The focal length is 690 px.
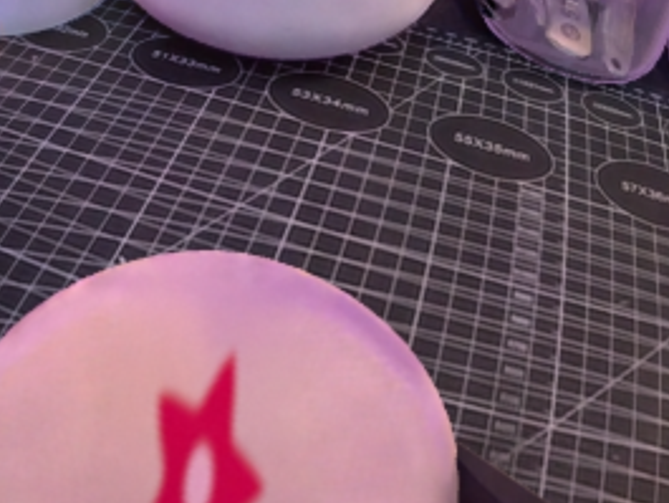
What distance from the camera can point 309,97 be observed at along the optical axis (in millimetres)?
279

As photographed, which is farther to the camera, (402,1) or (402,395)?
(402,1)

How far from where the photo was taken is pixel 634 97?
1.026ft

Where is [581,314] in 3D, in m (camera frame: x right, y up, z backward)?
(0.087, -0.024, -0.232)

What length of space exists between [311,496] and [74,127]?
0.661ft

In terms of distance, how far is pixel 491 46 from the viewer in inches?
12.59

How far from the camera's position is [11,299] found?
0.665 feet

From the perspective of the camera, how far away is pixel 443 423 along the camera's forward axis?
106mm

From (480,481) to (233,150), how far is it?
18.6cm

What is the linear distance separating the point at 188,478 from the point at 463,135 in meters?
0.214

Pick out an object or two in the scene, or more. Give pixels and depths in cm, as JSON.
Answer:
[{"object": "round whitish disc", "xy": [130, 471], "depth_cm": 9.3}]

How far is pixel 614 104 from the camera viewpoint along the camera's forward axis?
306mm

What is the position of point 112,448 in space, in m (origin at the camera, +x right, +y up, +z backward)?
(-0.031, -0.030, -0.095)

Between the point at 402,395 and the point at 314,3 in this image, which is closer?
the point at 402,395

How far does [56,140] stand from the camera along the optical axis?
0.245m

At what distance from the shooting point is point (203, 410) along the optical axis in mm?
101

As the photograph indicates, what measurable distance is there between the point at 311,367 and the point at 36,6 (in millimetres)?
242
